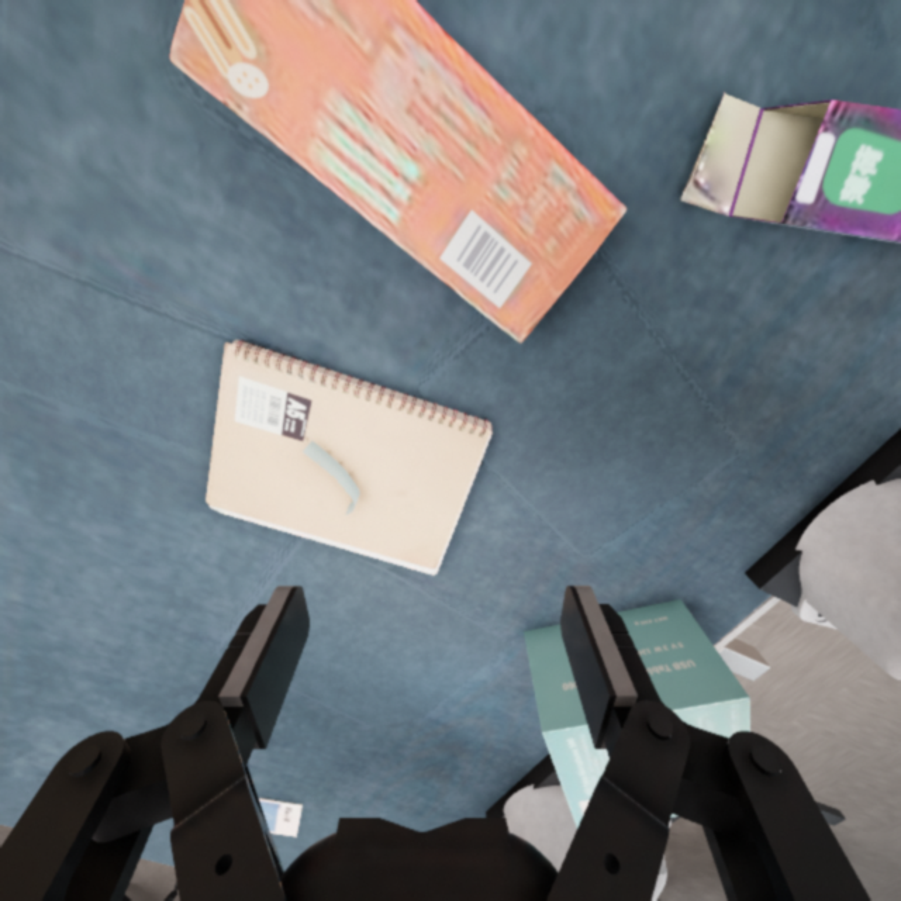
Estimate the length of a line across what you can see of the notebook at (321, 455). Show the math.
True size ≈ 21.0 cm
Edge pixels: (215, 421), (464, 502)
Apparent size = √((464 − 215)² + (502 − 421)²) = 262 px
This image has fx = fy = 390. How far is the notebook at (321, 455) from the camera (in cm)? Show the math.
Depth = focal length × true size ÷ apparent size = 390 × 21.0 ÷ 262 = 31.3 cm
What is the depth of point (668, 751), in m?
0.081
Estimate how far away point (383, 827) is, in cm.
7.2
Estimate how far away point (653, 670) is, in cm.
34.0
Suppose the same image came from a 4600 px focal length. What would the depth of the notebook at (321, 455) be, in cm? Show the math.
Depth = focal length × true size ÷ apparent size = 4600 × 21.0 ÷ 262 = 368.7 cm
